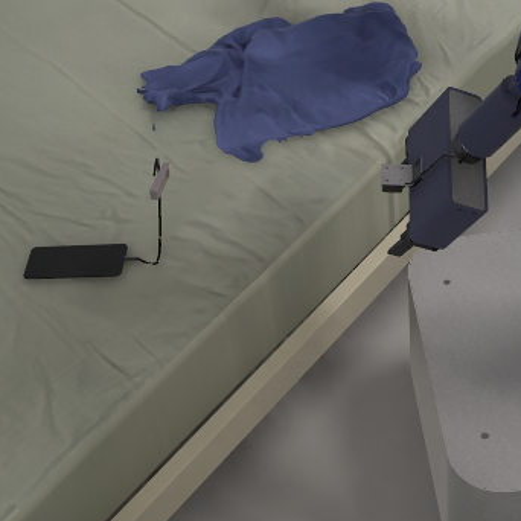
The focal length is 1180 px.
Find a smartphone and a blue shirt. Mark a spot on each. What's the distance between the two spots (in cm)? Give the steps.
Smartphone: pixel (108, 267), depth ≈ 184.9 cm
Blue shirt: pixel (306, 75), depth ≈ 214.8 cm
Difference in the image plane ≈ 47.4 cm
Depth difference = 214.8 - 184.9 = 29.9 cm
Distance = sqrt(difference in the image plane^2 + depth difference^2) = sqrt(47.4^2 + 29.9^2) = 56.0 cm
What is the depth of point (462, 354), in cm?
191.7
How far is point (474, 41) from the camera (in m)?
2.200
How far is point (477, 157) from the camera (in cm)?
120.8
